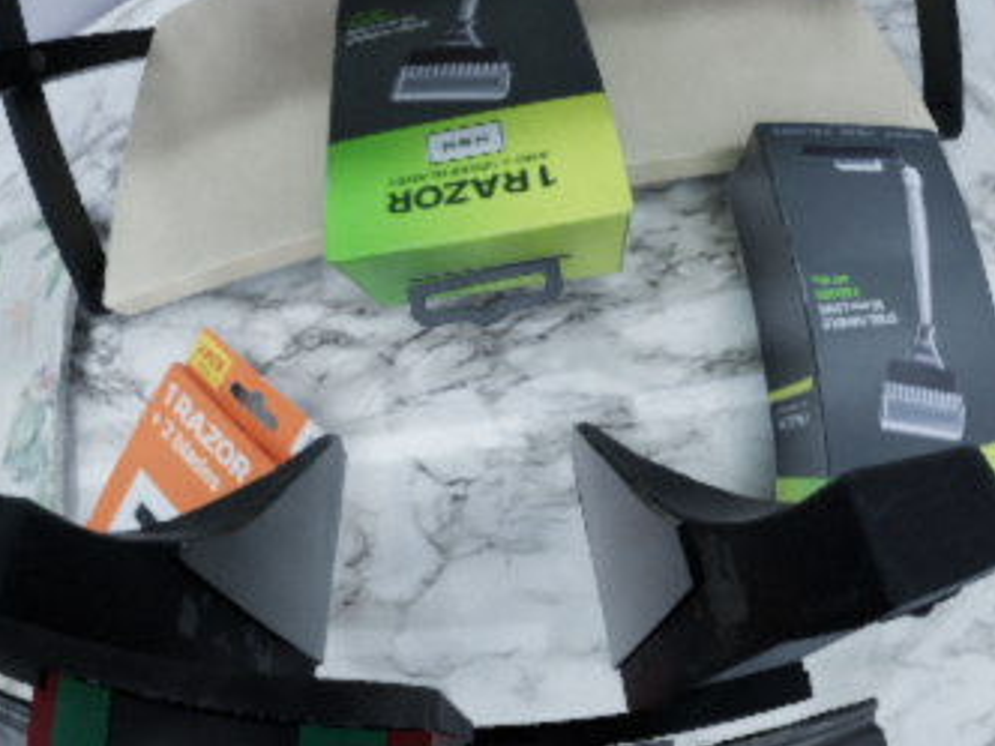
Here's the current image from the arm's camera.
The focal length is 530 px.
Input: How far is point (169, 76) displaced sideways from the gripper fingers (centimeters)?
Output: left 18.9 cm
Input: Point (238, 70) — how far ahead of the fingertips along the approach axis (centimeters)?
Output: 22.8 cm
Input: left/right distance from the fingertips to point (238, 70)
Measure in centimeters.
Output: left 12.8 cm
